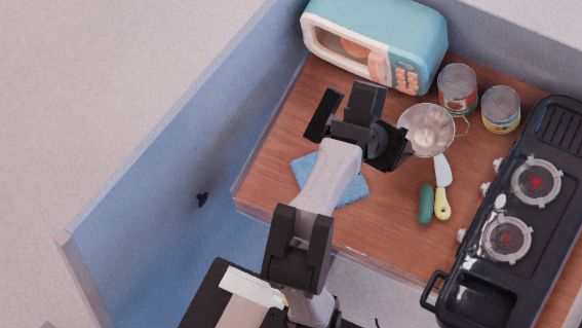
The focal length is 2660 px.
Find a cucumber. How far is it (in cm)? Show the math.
Location: (424, 195)
Edge pixels: (424, 225), (428, 184)
Apparent span = √((428 - 424)² + (225 - 184)²) = 41 px
Physical span ≈ 7.1 cm
Depth = focal length × physical span / apparent span = 2660 × 7.1 / 41 = 460.6 cm
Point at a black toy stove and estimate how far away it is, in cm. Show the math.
Location: (532, 256)
Edge pixels: (482, 200), (574, 245)
Apparent span = √((574 - 482)² + (245 - 200)²) = 102 px
Physical span ≈ 16.9 cm
Depth = focal length × physical span / apparent span = 2660 × 16.9 / 102 = 440.7 cm
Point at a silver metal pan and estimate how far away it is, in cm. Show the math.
Location: (432, 138)
Edge pixels: (413, 105), (447, 148)
Apparent span = √((447 - 413)² + (148 - 105)²) = 55 px
Physical span ≈ 9.2 cm
Depth = focal length × physical span / apparent span = 2660 × 9.2 / 55 = 444.9 cm
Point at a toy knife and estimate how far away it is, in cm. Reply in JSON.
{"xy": [440, 169], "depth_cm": 446.7}
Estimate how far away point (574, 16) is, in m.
5.36
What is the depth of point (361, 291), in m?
5.15
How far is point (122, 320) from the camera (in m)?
4.69
